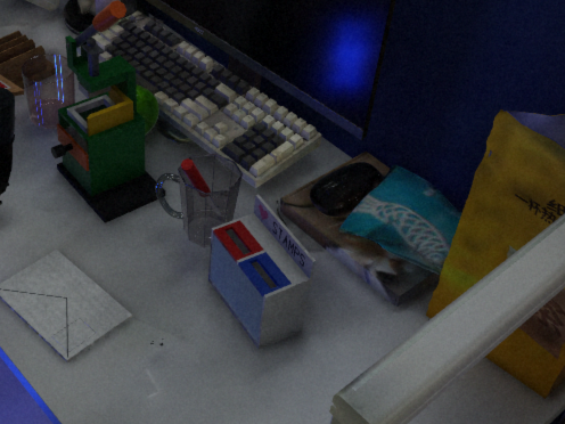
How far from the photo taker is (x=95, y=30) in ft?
3.382

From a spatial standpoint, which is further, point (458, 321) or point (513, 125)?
point (513, 125)

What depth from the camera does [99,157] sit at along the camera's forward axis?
1.135 metres

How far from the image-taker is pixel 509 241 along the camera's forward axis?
93.9 cm

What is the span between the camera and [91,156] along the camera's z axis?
112.3 cm

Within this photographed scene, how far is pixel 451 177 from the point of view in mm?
1171

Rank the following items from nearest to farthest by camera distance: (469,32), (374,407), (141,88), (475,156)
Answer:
(374,407) < (469,32) < (475,156) < (141,88)

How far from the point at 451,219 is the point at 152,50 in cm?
57.5

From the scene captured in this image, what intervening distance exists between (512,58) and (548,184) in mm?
215

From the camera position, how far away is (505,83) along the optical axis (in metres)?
1.041

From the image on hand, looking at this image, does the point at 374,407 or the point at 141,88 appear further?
the point at 141,88

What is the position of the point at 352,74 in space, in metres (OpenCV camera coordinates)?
(0.084, -0.166, 1.033)

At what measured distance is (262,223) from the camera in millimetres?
1043

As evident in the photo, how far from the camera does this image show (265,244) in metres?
1.018

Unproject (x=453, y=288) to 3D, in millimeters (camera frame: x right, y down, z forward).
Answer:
(204, 92, 1033)

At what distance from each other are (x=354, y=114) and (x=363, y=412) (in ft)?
2.170

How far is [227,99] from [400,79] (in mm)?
280

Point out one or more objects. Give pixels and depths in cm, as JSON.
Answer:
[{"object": "green press machine", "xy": [106, 147], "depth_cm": 113.2}, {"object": "box", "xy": [275, 275], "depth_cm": 98.4}, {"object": "black computer mouse", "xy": [341, 198], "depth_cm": 115.2}]
